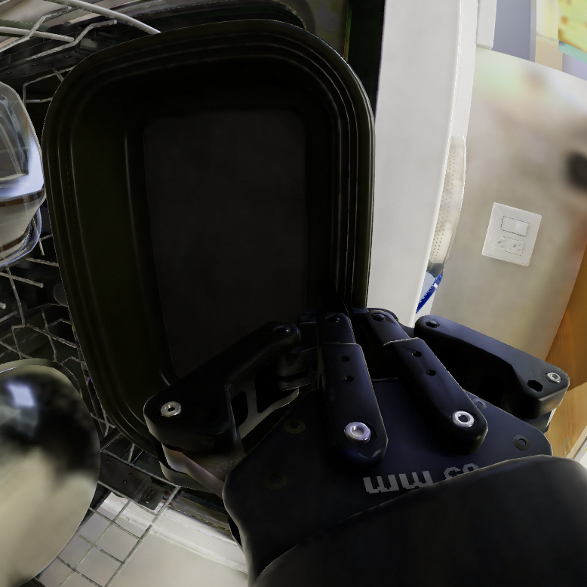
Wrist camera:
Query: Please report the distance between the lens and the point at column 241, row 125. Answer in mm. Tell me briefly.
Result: In camera coordinates, the point at column 241, row 125 has a depth of 166mm.
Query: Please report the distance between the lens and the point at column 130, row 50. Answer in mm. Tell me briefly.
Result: In camera coordinates, the point at column 130, row 50 has a depth of 114mm.
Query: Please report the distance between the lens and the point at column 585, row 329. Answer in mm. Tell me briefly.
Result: In camera coordinates, the point at column 585, row 329 has a depth of 631mm.
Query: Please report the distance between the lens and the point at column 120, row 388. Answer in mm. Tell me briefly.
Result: In camera coordinates, the point at column 120, row 388 has a depth of 209mm.
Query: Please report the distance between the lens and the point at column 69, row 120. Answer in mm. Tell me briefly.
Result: In camera coordinates, the point at column 69, row 120 has a depth of 140mm.
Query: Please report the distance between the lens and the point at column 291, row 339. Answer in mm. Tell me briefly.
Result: In camera coordinates, the point at column 291, row 339 has a depth of 116mm.
